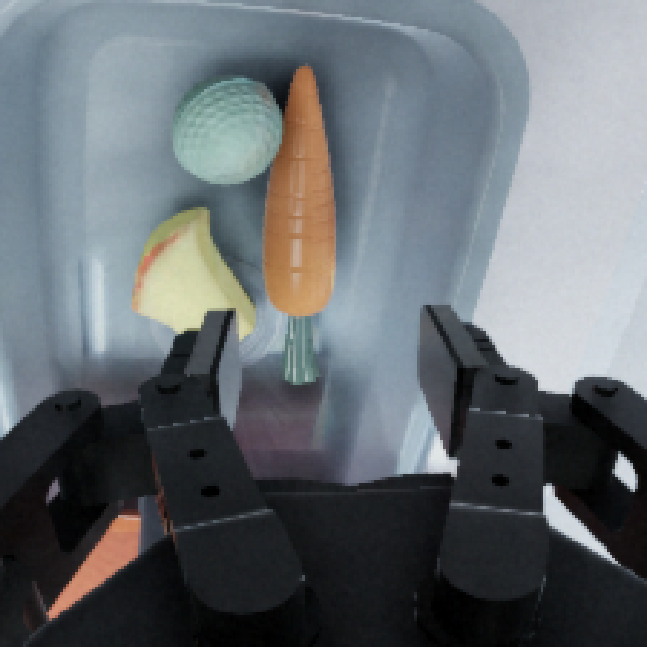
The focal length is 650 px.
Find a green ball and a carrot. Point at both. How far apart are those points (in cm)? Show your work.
Green ball: pixel (228, 125), depth ≈ 20.5 cm
Carrot: pixel (300, 182), depth ≈ 23.5 cm
Gap across the image ≈ 2.6 cm
Depth gap = 23.5 − 20.5 = 3.0 cm
Distance = √(gap across the image² + depth gap²) = √(2.6² + 3.0²) = 4.0 cm
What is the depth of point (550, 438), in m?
0.114
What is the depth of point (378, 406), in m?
0.297
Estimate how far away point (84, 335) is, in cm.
28.2
